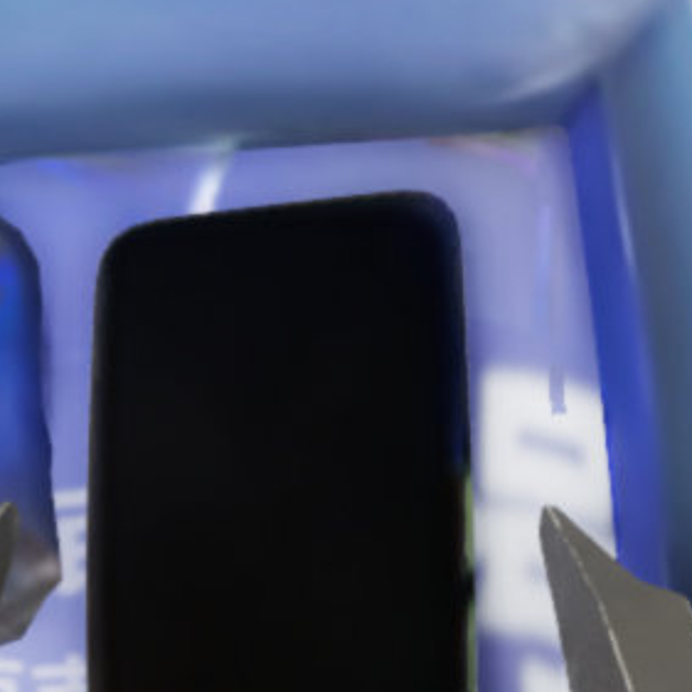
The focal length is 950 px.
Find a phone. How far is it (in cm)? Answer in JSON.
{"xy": [267, 451], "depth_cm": 18.5}
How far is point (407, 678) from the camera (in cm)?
17.6
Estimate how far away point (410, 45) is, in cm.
16.7
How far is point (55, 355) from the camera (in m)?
0.20
